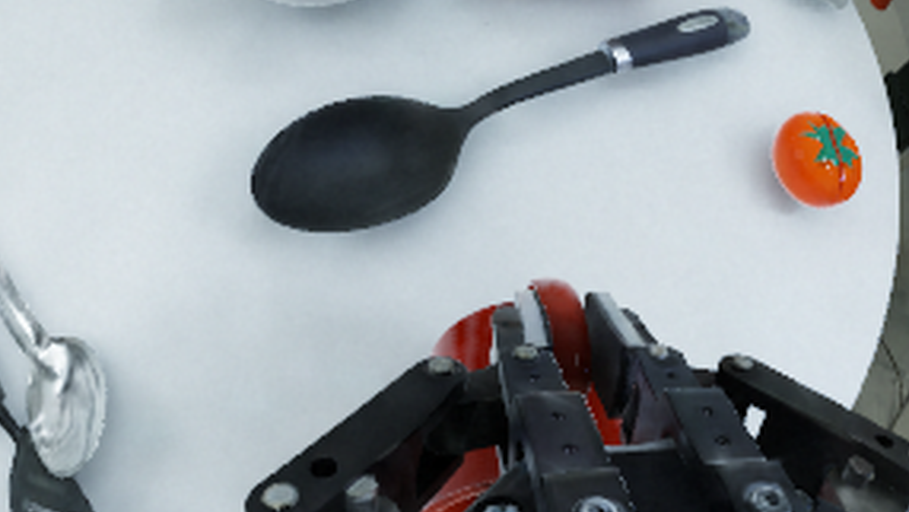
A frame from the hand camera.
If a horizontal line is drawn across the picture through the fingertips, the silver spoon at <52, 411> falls below it.
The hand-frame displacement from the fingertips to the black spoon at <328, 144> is 10 cm left, 3 cm up and 15 cm forward.
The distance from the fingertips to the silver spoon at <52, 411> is 29 cm.
